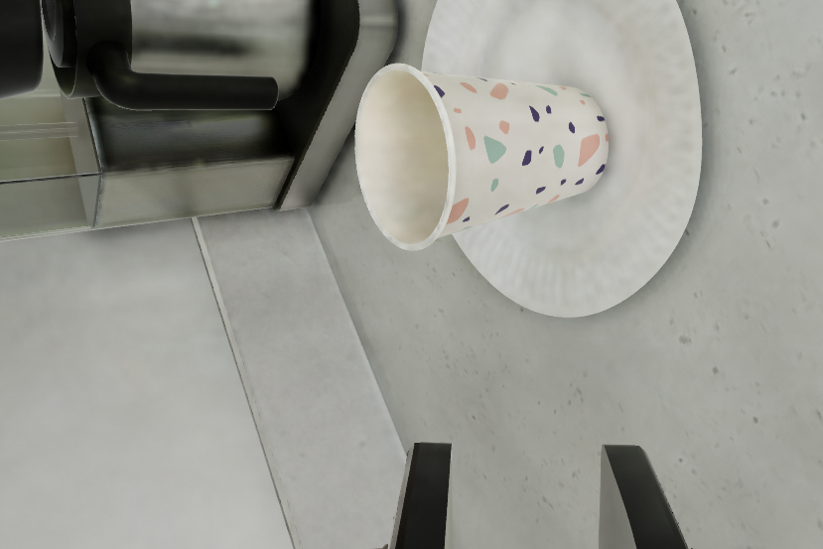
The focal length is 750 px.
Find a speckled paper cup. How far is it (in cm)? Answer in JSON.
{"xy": [502, 149], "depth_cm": 34.1}
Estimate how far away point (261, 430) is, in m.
0.589
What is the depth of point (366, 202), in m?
0.383
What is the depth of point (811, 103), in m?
0.304
